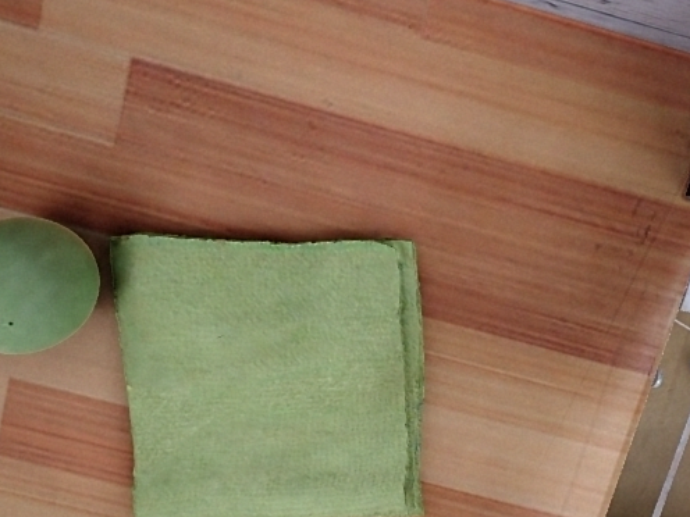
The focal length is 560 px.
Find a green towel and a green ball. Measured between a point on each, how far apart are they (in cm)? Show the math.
Green towel: pixel (246, 421), depth ≈ 19.1 cm
Green ball: pixel (45, 303), depth ≈ 15.7 cm
Gap in the image plane ≈ 6.6 cm
Depth gap = 19.1 - 15.7 = 3.4 cm
Distance = √(gap in the image plane² + depth gap²) = √(6.6² + 3.4²) = 7.4 cm
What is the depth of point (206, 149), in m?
0.186
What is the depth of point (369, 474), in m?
0.194
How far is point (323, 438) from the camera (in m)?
0.192
